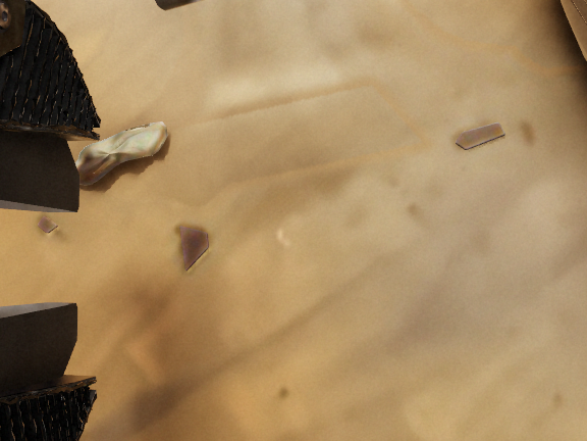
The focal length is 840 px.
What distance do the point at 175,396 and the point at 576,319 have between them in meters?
0.107

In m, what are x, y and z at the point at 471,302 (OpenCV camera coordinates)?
(0.046, 0.021, 0.215)

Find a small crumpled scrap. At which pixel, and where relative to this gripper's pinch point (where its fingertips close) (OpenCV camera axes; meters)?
(127,146), offset (0.010, -0.029, 0.027)

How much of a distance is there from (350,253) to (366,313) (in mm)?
16

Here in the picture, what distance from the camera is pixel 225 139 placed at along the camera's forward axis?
229 millimetres

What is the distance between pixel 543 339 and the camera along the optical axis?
211 millimetres

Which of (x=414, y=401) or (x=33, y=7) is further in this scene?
(x=414, y=401)

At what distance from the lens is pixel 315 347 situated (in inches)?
8.68

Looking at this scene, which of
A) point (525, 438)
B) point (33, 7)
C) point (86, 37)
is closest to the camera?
point (33, 7)

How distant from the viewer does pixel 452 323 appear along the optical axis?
0.215m

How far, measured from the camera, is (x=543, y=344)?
0.692ft

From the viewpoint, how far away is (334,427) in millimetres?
218

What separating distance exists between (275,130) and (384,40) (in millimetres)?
38

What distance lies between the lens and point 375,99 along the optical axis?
22.3 centimetres

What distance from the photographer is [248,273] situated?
0.225 metres

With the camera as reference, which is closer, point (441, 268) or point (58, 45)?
point (58, 45)

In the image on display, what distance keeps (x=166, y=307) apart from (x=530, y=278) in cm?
9.7

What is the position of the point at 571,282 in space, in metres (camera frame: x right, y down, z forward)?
(0.071, 0.016, 0.211)
